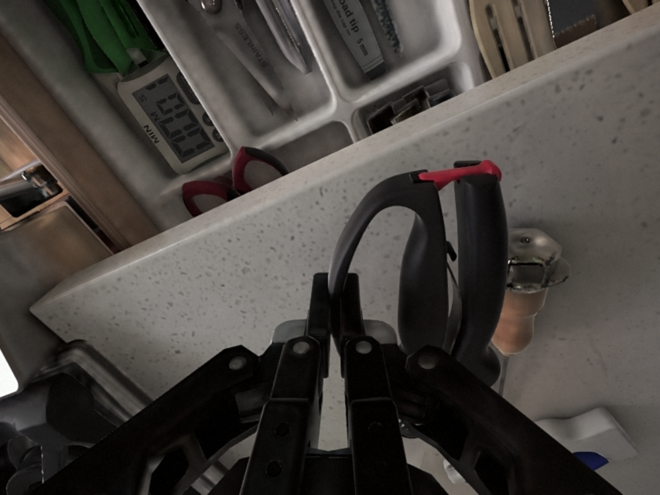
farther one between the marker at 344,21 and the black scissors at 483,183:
marker
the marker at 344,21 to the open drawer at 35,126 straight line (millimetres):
227
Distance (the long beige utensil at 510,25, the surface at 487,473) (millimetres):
261
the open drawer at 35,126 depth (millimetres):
264
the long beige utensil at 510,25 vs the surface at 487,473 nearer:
surface at 487,473
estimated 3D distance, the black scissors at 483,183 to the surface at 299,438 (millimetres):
88
